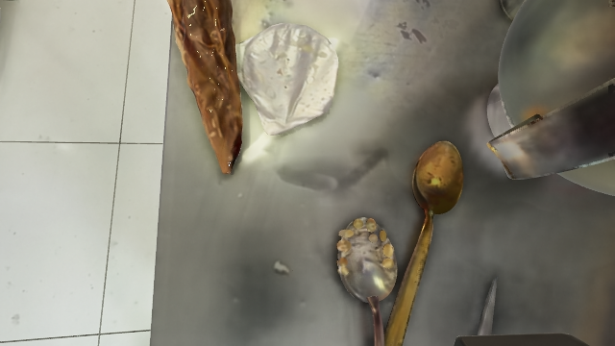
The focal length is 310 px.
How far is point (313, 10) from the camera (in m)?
0.30
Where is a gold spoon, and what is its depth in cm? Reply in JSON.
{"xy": [436, 185], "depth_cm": 27.3}
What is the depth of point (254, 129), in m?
0.26
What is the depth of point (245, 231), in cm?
23.8
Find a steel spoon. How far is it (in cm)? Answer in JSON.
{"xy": [373, 278], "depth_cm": 24.2}
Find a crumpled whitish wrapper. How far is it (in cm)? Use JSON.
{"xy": [300, 87], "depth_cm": 26.5}
